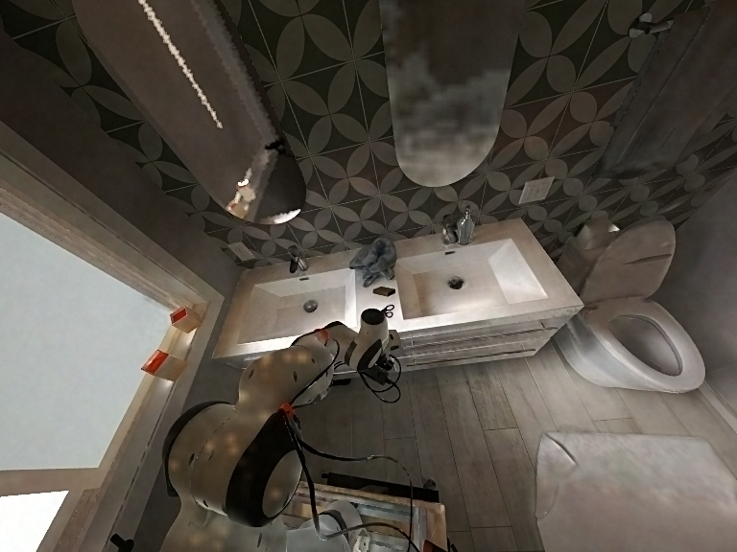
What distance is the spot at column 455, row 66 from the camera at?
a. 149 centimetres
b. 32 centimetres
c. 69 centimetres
c

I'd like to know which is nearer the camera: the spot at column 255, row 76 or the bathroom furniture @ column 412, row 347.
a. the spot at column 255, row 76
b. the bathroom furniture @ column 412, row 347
a

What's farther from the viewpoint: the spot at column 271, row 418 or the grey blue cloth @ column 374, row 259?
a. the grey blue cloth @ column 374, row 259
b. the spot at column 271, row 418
a

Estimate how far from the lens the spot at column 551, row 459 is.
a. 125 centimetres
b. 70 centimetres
a

